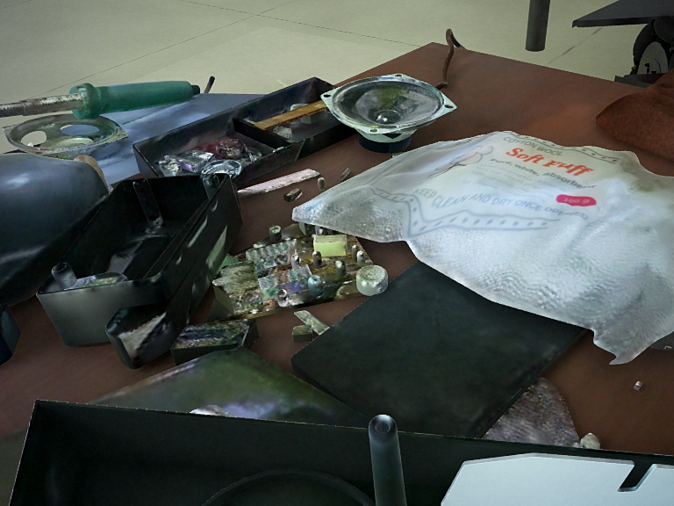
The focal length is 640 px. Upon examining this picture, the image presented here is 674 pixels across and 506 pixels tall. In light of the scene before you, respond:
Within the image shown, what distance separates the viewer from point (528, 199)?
32.3cm

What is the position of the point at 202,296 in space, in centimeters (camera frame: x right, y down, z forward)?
(-7.1, 2.3, 33.7)

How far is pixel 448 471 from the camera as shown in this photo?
0.220 m

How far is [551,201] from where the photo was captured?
12.68 inches

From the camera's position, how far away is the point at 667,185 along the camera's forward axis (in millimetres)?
326

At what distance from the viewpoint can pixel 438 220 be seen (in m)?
0.343

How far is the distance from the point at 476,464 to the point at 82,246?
24.2 centimetres

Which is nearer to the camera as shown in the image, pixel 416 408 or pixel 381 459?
pixel 381 459

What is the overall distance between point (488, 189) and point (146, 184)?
7.79 inches

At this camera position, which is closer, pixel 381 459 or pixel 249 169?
pixel 381 459

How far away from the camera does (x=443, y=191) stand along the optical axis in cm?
35.2

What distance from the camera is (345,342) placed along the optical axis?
0.304m

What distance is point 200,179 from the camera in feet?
1.234

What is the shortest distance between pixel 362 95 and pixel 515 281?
23.1 centimetres

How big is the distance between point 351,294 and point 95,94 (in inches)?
11.71

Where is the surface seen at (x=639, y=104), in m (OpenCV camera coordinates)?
(0.212, -0.104, 0.446)

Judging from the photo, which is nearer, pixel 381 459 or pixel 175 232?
pixel 381 459
